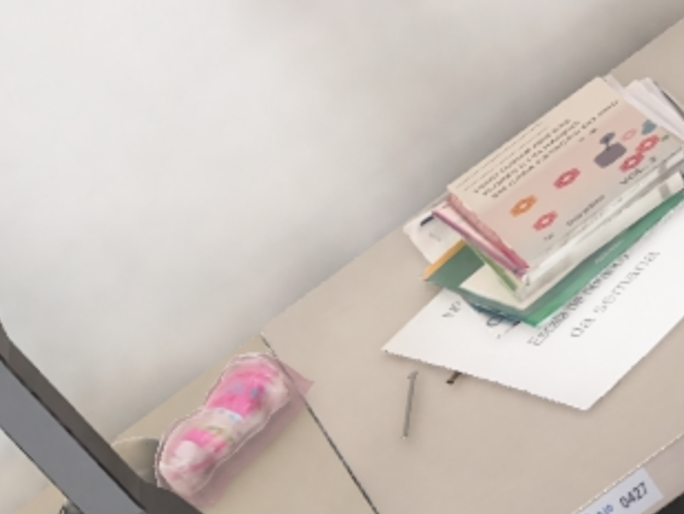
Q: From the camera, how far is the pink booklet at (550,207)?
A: about 2.79 metres
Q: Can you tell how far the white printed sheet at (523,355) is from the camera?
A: about 2.69 metres
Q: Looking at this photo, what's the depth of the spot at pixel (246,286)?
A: about 3.01 metres
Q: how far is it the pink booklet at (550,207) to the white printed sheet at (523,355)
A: about 0.15 metres
